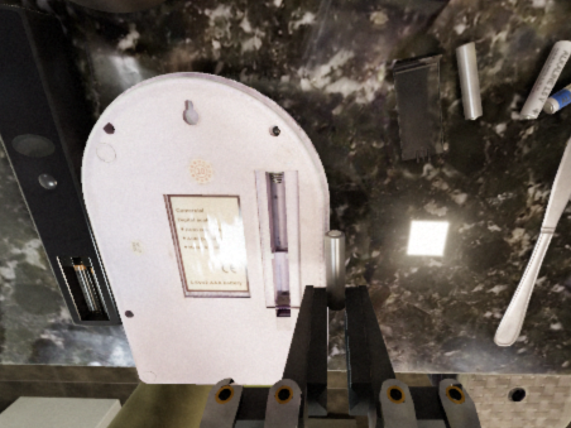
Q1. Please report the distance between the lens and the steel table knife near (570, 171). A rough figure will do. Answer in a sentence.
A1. The camera sees the steel table knife near (570, 171) at a depth of 16cm.

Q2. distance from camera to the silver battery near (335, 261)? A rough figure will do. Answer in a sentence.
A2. The silver battery near (335, 261) sits 13cm from the camera.

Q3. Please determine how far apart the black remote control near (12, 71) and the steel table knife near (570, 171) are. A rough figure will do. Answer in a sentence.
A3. The distance from the black remote control near (12, 71) to the steel table knife near (570, 171) is 37cm.

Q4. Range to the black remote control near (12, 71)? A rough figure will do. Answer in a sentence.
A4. The distance from the camera to the black remote control near (12, 71) is 19cm.

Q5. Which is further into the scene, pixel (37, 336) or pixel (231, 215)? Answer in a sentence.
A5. Of pixel (37, 336) and pixel (231, 215), the one sitting further away is pixel (37, 336).

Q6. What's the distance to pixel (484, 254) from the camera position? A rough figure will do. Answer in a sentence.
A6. The range from the camera to pixel (484, 254) is 19cm.

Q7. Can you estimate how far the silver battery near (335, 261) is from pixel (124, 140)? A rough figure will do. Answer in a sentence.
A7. Measured point to point, pixel (124, 140) and the silver battery near (335, 261) are 14cm apart.

